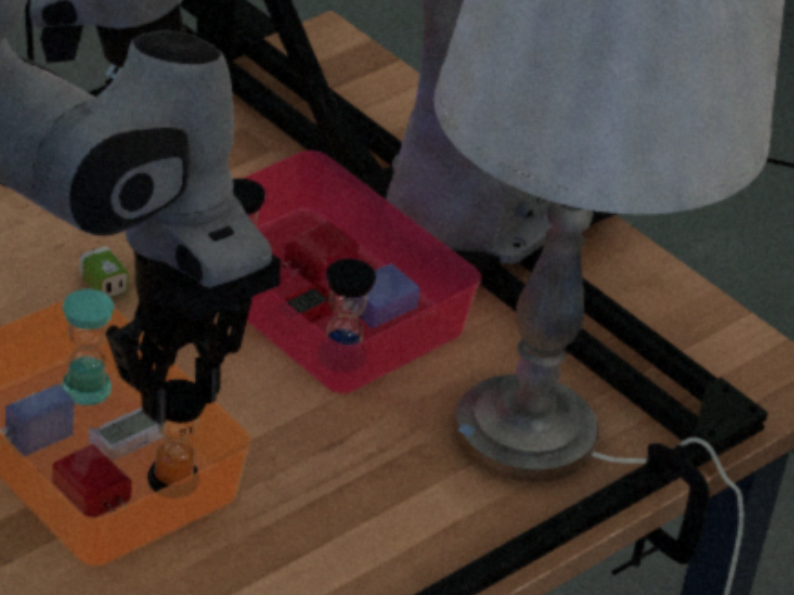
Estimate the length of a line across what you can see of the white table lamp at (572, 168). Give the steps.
Physical span ≈ 22.2 cm
Edges: (467, 157), (744, 187)
Span in pixels = √((744 - 467)² + (187 - 157)²) = 279 px
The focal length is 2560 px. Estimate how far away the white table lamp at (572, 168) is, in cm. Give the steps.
Depth = focal length × physical span / span in pixels = 2560 × 22.2 / 279 = 203.7 cm
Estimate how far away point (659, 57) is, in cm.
194.3
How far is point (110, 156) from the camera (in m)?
1.943
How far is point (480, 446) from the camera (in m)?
2.317
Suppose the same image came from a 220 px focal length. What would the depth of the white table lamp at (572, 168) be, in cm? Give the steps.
Depth = focal length × physical span / span in pixels = 220 × 22.2 / 279 = 17.5 cm
